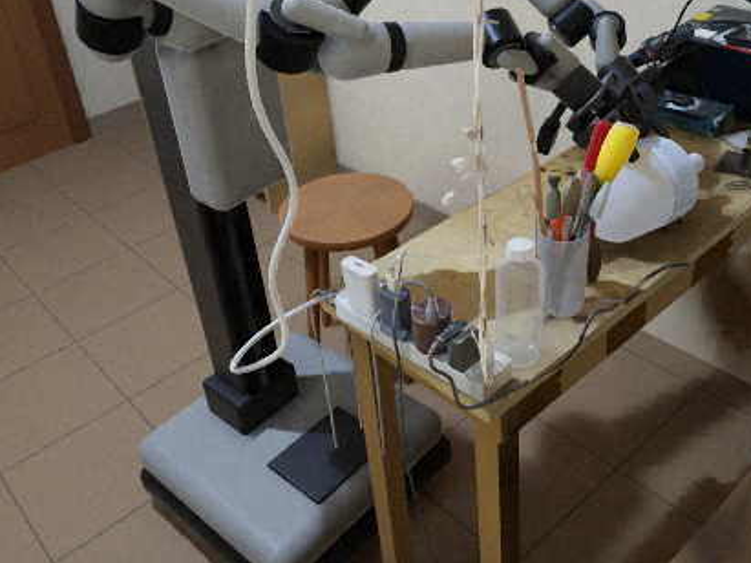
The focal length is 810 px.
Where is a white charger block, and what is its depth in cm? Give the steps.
Location: (353, 267)
Edge pixels: (357, 258), (368, 317)
Size in the image = sqrt((368 - 357)**2 + (317 - 258)**2) = 60 px
Actual size ~ 7.8 cm
Depth = focal length * actual size / size in the image = 810 * 7.8 / 60 = 105.3 cm
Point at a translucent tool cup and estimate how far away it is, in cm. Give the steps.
Location: (572, 280)
Edge pixels: (563, 223), (563, 318)
Size in the image = 318 - 223 = 95 px
Actual size ~ 12.0 cm
Depth = focal length * actual size / size in the image = 810 * 12.0 / 95 = 102.3 cm
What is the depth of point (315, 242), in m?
1.79
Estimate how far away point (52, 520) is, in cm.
176.7
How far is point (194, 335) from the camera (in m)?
2.27
